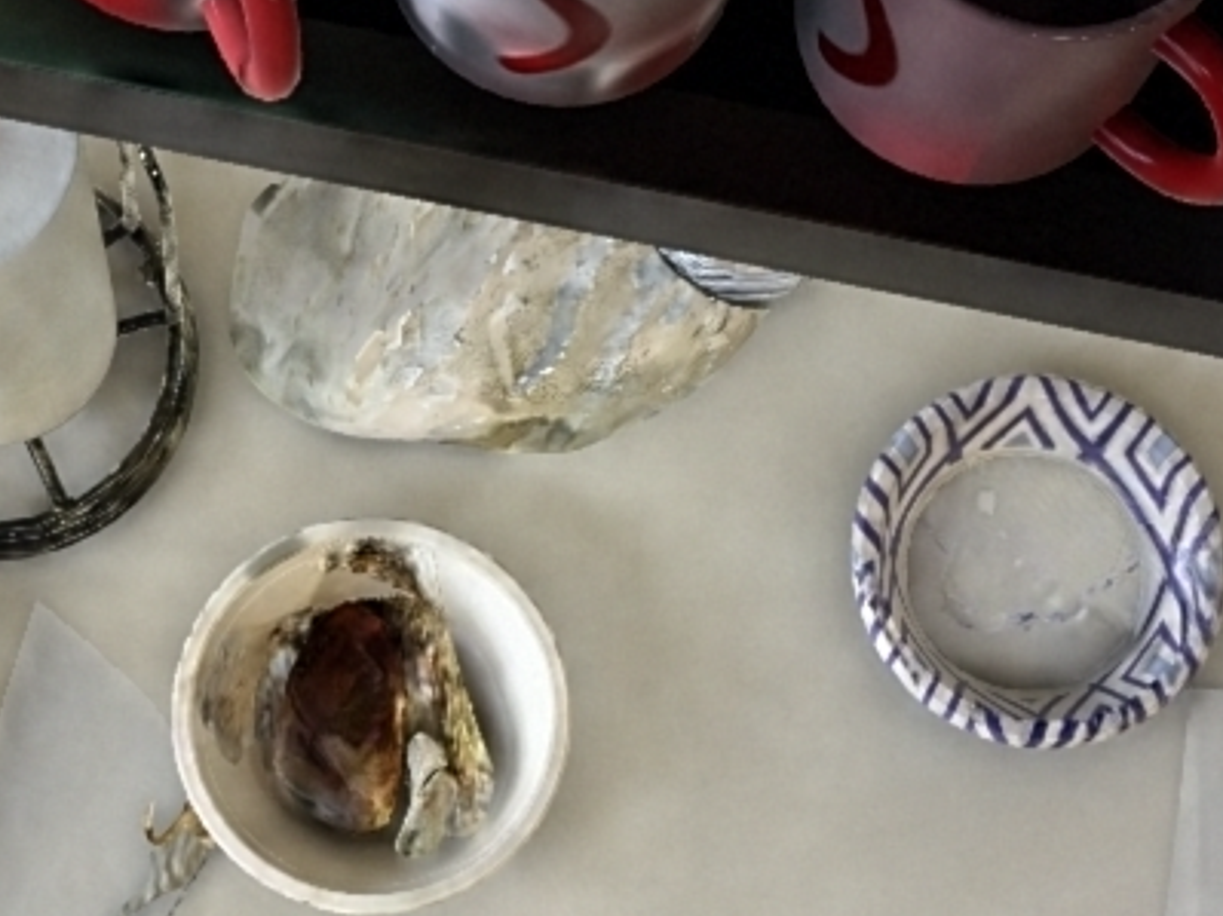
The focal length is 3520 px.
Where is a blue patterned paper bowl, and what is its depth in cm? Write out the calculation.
Location: (1074, 549)
Endpoints: (1040, 373), (1040, 746)
Apparent size = 746 - 373 = 373 px
Physical size: about 15.1 cm
Distance = focal length * physical size / apparent size = 3520 * 15.1 / 373 = 142.5 cm
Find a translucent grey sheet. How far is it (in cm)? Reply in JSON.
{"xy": [87, 877], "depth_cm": 141.9}
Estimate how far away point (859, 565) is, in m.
1.41
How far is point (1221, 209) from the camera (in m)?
0.80
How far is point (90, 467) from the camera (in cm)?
145.2
